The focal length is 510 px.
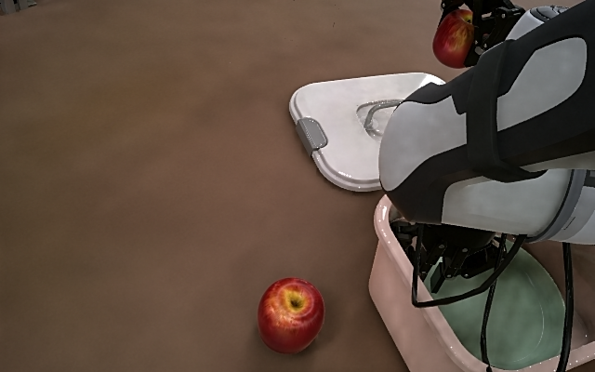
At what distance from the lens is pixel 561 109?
7.80 inches

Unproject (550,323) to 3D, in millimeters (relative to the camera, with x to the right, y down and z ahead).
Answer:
(324, 175, 652)

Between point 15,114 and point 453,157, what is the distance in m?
0.687

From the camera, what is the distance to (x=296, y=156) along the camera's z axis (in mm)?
792

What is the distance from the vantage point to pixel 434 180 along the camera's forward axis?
304 mm

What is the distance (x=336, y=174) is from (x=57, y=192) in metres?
0.384

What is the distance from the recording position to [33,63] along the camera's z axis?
82.3 centimetres

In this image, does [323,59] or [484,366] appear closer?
[484,366]

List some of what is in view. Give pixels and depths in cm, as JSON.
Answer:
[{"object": "apple", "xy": [450, 48], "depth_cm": 67.0}]

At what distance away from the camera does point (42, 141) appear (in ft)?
2.362

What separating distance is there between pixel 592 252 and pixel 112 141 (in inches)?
26.51

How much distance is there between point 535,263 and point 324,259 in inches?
11.27

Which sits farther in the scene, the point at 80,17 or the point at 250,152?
the point at 80,17

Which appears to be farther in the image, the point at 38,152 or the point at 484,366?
the point at 38,152

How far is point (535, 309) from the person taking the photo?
0.669 metres

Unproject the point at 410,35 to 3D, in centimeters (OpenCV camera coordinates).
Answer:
(24.4, -32.4, 109.9)

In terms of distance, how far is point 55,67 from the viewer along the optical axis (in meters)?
0.827

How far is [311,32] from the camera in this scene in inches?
40.72
